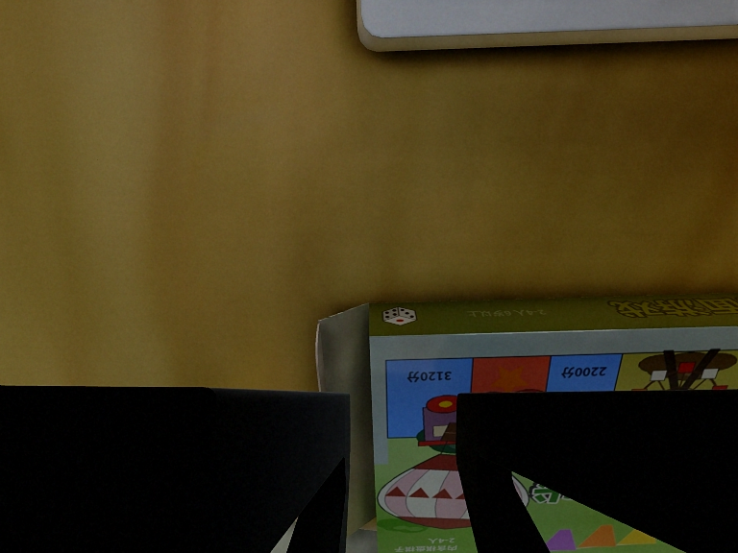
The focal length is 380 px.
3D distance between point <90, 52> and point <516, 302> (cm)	14.8
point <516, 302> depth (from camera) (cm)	13.2
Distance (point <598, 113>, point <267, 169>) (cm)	9.9
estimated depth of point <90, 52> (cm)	10.5
